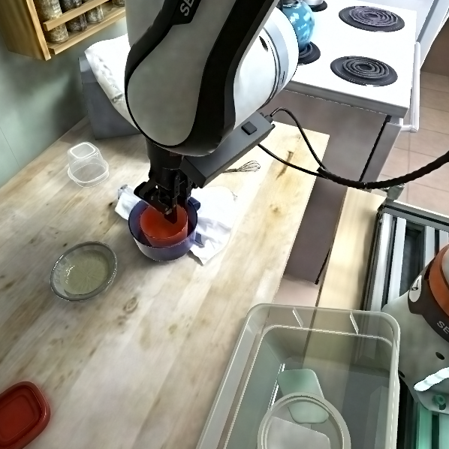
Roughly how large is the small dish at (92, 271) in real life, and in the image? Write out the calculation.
Physical size: about 9.8 cm
Edge pixels: (59, 297), (109, 247)
Size in the image = sqrt((109 - 59)^2 + (297 - 247)^2) = 71 px
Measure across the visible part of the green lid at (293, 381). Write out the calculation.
Physical size: about 5.9 cm
Edge pixels: (277, 381), (319, 383)
Size in the image = sqrt((319 - 277)^2 + (383 - 381)^2) = 42 px
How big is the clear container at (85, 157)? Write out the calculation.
Physical size: about 7.8 cm
Edge pixels: (72, 147), (98, 183)
Size in the image = sqrt((98 - 72)^2 + (183 - 147)^2) = 44 px
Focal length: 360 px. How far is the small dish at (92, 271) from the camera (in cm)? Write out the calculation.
Depth = focal length * physical size / size in the image = 360 * 9.8 / 71 = 49.7 cm
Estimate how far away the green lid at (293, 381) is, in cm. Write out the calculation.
Depth = focal length * physical size / size in the image = 360 * 5.9 / 42 = 50.6 cm
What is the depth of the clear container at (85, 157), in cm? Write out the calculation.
Depth = focal length * physical size / size in the image = 360 * 7.8 / 44 = 63.8 cm
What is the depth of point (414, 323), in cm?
43.2
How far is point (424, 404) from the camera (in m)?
0.44
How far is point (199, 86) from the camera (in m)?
0.24
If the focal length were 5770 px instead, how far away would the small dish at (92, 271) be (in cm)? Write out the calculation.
Depth = focal length * physical size / size in the image = 5770 * 9.8 / 71 = 796.4 cm
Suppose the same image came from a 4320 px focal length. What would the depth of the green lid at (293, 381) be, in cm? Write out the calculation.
Depth = focal length * physical size / size in the image = 4320 * 5.9 / 42 = 606.9 cm
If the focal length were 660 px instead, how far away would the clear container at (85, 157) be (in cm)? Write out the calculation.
Depth = focal length * physical size / size in the image = 660 * 7.8 / 44 = 117.0 cm
